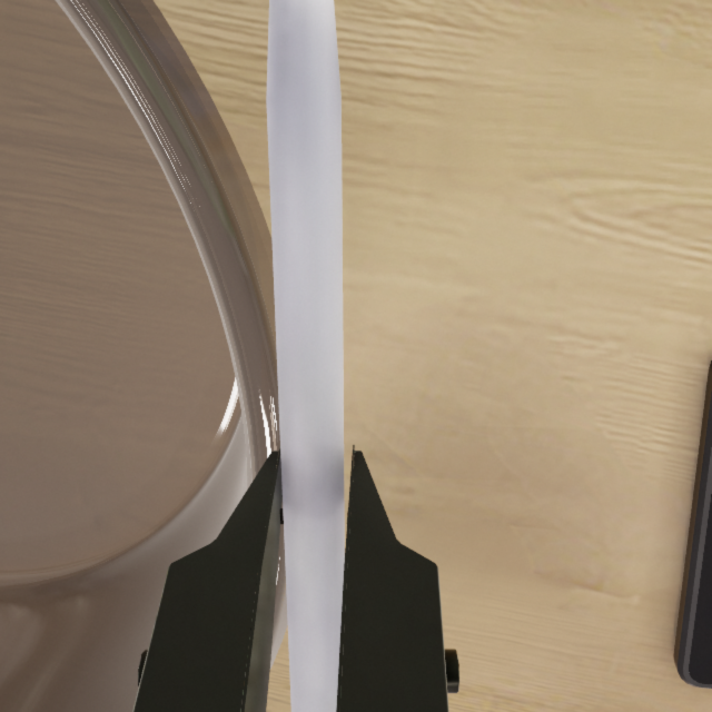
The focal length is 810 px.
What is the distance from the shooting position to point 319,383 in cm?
12.9

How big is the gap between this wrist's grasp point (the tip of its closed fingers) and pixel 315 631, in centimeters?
3.2

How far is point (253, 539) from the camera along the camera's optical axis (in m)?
0.115

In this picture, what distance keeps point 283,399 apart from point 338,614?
4.4cm

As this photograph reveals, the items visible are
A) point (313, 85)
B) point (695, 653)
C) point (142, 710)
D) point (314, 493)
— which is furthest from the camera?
point (695, 653)

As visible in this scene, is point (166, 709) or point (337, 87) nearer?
point (166, 709)

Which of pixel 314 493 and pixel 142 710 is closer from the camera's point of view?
pixel 142 710

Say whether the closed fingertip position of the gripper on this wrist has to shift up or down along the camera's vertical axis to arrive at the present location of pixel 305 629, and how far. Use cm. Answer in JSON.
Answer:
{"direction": "down", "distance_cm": 3.2}

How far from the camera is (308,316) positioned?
0.407 feet

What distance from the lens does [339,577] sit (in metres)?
0.146

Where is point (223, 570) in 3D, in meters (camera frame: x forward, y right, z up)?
(0.108, -0.018, -0.029)

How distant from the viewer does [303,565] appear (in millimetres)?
142

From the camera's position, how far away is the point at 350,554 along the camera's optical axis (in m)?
0.111

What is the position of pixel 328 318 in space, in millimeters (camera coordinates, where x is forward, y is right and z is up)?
(125, -4, 6)

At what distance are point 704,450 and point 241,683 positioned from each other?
27.8cm

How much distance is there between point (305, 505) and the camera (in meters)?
0.137

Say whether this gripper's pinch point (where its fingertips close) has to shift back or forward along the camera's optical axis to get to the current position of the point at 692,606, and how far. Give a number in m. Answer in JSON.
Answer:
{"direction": "forward", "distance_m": 0.205}

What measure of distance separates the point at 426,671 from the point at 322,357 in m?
0.051

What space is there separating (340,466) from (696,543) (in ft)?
0.838

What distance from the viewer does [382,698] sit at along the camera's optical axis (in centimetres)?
9.2

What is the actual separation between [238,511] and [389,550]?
2.4 cm

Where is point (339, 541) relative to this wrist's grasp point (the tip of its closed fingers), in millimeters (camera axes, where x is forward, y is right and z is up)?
(-1, 5, -15)

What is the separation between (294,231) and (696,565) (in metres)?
0.290

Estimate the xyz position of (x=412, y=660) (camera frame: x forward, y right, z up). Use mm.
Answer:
(96, 7, -36)

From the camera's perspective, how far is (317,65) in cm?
11.1

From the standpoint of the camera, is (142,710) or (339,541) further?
(339,541)

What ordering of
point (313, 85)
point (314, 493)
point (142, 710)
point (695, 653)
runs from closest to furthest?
point (142, 710)
point (313, 85)
point (314, 493)
point (695, 653)
